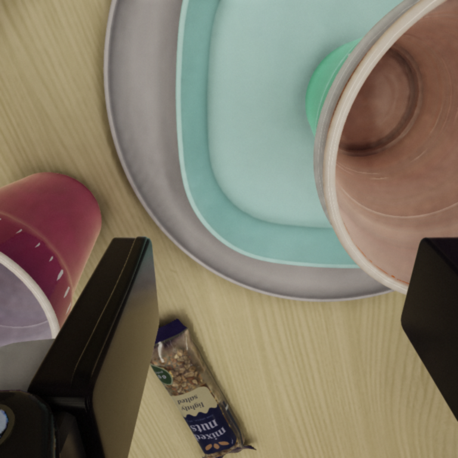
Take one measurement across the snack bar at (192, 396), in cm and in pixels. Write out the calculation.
True size ~ 3.7 cm
Opposite edges: (176, 406), (217, 383)
Size in pixels = sqrt((217 - 176)**2 + (406 - 383)**2) = 47 px
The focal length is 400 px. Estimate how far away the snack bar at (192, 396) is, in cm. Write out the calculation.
Distance from the camera = focal length * true size / size in pixels = 400 * 3.7 / 47 = 31.5 cm
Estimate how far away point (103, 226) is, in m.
0.27
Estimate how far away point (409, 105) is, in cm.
21.3
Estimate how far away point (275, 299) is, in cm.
29.4
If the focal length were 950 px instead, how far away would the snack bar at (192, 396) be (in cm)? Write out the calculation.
Distance from the camera = focal length * true size / size in pixels = 950 * 3.7 / 47 = 74.8 cm
